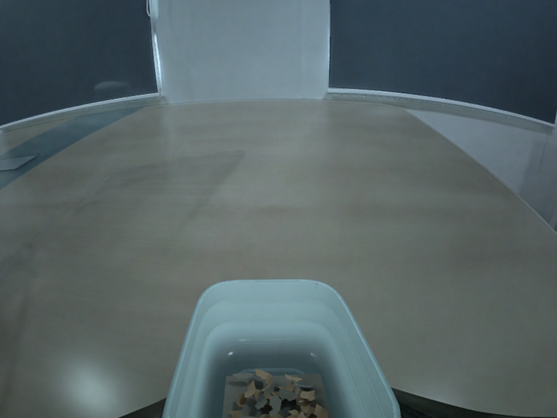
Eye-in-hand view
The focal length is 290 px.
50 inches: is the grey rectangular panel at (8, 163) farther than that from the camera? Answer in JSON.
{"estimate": false}
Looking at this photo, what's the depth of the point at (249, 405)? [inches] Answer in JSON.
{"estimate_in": 2.9}
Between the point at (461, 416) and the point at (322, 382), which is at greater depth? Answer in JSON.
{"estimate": "point at (322, 382)"}
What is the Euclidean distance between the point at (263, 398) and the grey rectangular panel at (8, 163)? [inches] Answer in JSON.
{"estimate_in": 37.2}
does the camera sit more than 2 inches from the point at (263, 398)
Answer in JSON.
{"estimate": true}
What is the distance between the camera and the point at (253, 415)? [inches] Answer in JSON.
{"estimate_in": 2.8}
